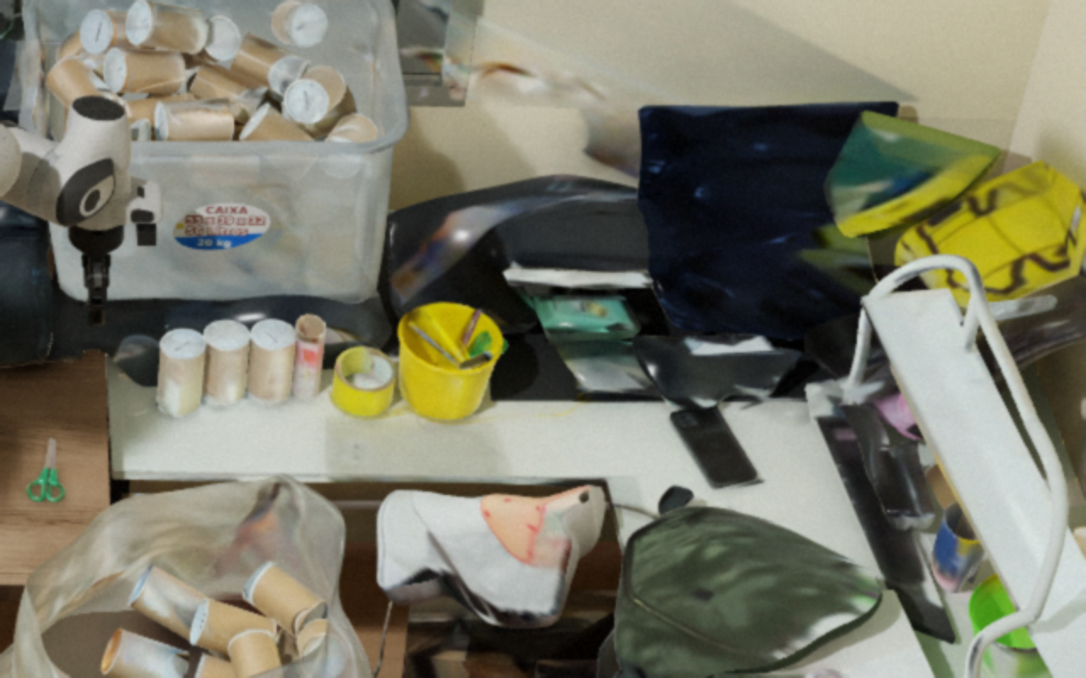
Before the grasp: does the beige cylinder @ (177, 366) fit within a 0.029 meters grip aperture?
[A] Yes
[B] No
B
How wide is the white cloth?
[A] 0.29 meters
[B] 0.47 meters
A
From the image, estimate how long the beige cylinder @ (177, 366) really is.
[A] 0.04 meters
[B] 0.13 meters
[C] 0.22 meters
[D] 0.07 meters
B
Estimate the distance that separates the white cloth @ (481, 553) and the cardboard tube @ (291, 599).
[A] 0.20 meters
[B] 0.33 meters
B
